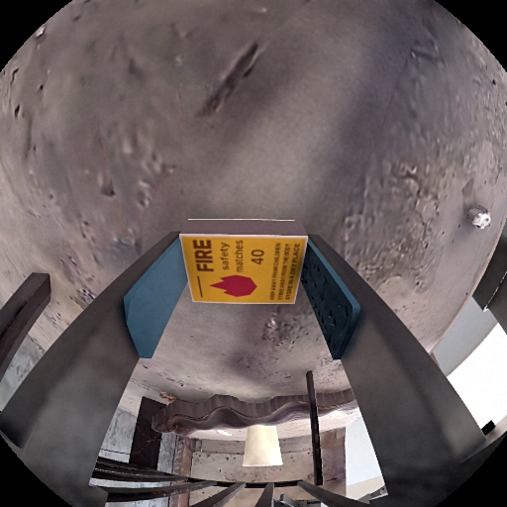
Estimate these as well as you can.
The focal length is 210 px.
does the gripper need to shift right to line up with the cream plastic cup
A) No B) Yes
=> B
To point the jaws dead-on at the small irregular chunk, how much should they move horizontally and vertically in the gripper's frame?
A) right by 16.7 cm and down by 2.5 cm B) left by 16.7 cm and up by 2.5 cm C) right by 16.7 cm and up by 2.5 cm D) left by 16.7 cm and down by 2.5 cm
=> C
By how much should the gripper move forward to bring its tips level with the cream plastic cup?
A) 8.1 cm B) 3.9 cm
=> B
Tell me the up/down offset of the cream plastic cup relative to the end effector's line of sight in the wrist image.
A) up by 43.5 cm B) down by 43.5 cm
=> B
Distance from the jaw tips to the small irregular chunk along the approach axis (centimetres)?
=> 0.9 cm
